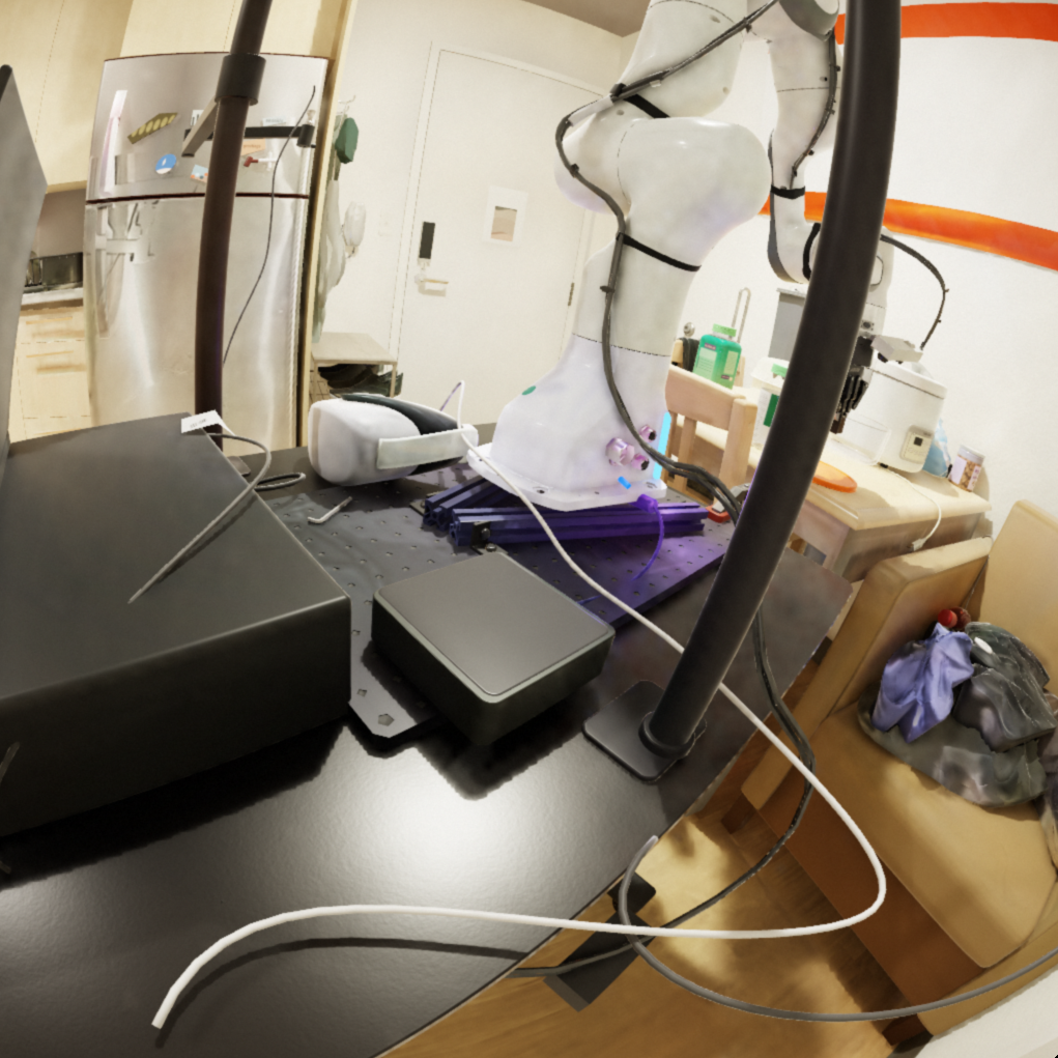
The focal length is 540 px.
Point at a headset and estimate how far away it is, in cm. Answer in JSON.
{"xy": [367, 429], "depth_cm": 50.6}
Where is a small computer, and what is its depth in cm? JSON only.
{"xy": [459, 649], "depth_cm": 30.2}
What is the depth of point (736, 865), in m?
0.915
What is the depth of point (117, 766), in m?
0.204
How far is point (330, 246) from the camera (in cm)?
189.6
